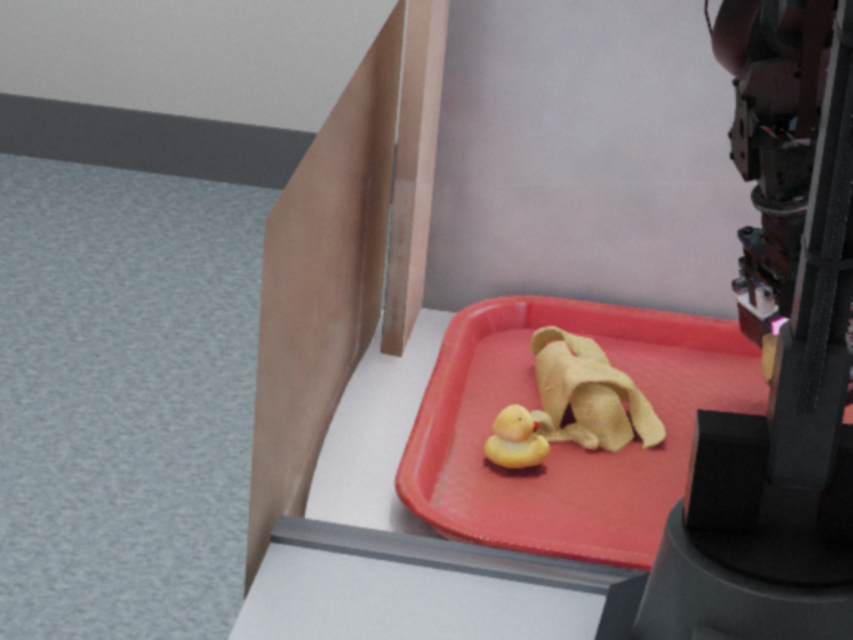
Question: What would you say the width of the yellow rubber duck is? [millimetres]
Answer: 32 mm

